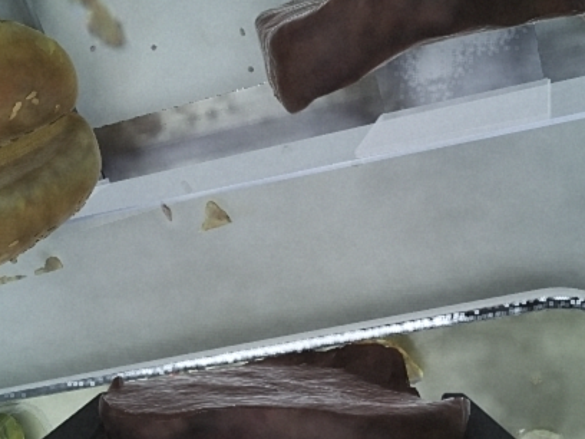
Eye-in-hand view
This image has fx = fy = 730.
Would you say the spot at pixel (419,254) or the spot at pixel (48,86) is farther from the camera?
The spot at pixel (419,254)
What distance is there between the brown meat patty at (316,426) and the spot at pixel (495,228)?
103 millimeters
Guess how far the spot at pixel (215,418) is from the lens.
119 millimeters
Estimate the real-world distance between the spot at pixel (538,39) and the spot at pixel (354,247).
77 millimeters
